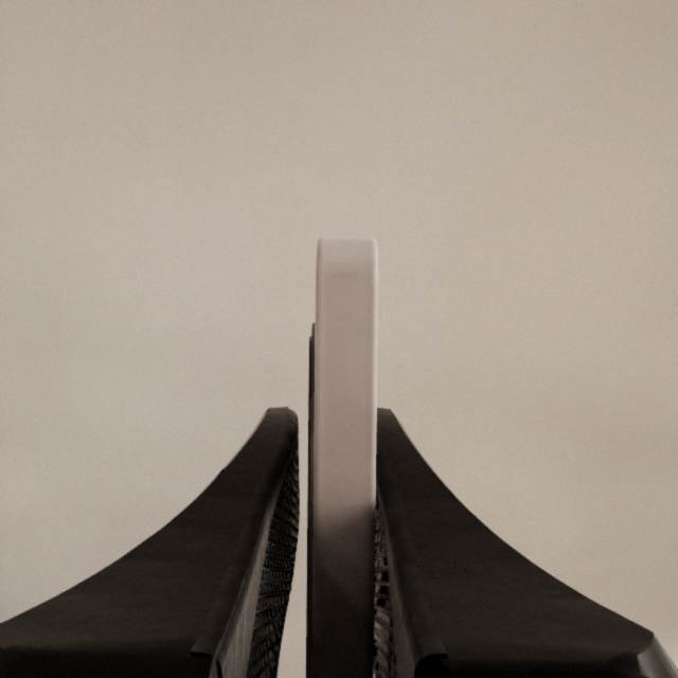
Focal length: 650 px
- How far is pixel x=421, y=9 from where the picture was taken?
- 32.9cm.
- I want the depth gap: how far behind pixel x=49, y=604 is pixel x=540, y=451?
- 44.9cm.
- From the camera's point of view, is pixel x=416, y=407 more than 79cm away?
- No.
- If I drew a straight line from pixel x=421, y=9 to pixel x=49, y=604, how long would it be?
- 33.7cm.
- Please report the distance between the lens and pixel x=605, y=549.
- 58.0cm.
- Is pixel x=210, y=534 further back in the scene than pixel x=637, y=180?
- No.
